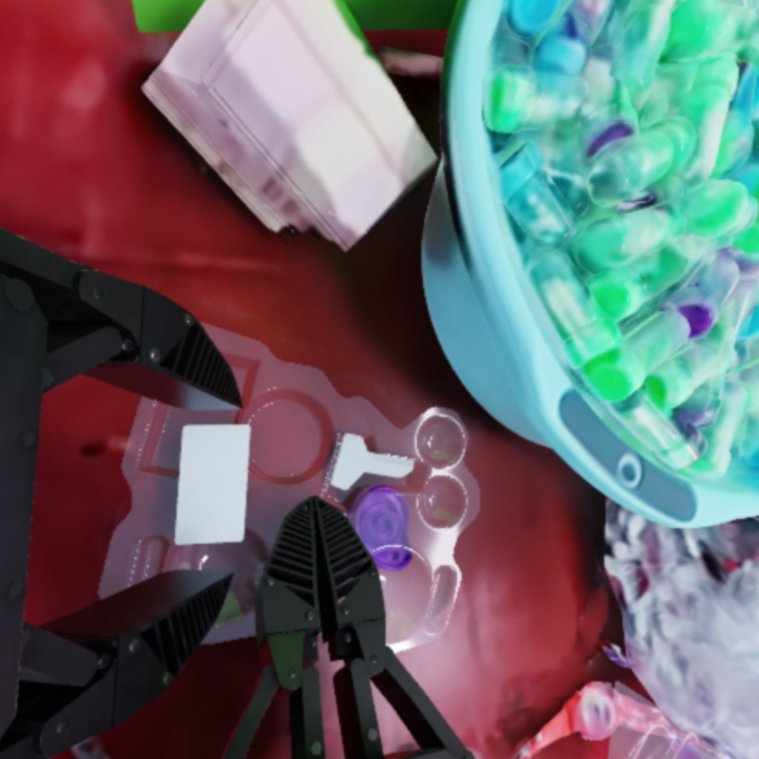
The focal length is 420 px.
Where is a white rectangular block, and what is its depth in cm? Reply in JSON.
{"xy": [200, 479], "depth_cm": 19.2}
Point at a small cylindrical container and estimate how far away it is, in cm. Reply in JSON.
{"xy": [717, 282], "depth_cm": 18.4}
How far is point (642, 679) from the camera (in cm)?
27.0
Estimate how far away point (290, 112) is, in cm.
16.3
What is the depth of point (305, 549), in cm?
19.4
